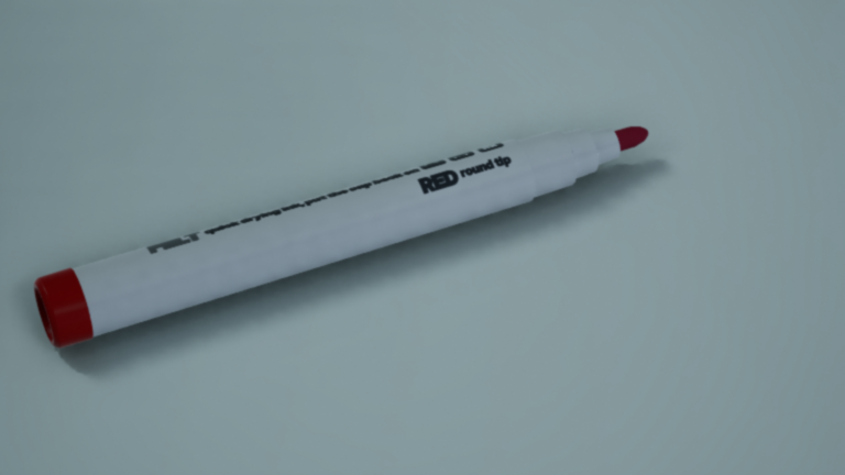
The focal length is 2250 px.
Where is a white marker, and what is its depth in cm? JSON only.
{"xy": [174, 264], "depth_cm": 40.2}
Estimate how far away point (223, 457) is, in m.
0.385
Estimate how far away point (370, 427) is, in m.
0.389
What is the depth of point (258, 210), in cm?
42.9
